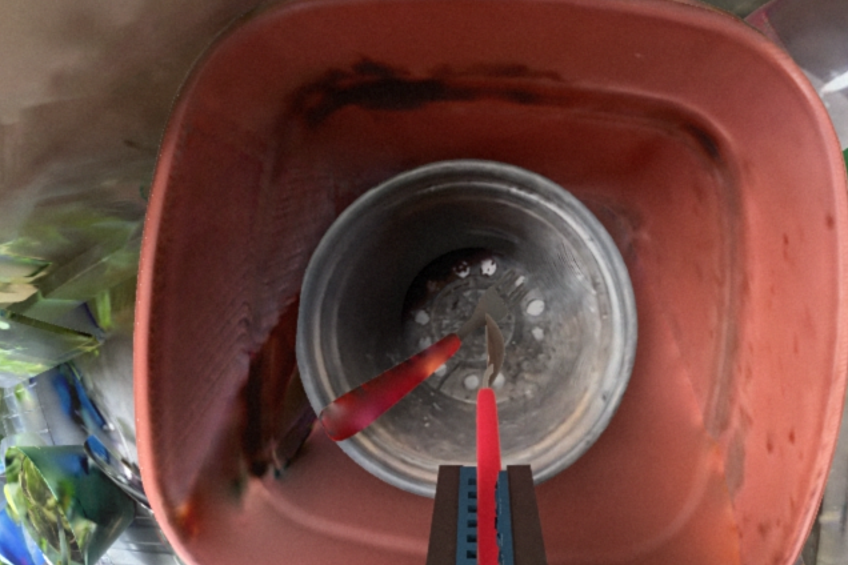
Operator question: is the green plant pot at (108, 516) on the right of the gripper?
no

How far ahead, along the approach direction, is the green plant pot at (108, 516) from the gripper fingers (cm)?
5.0 cm

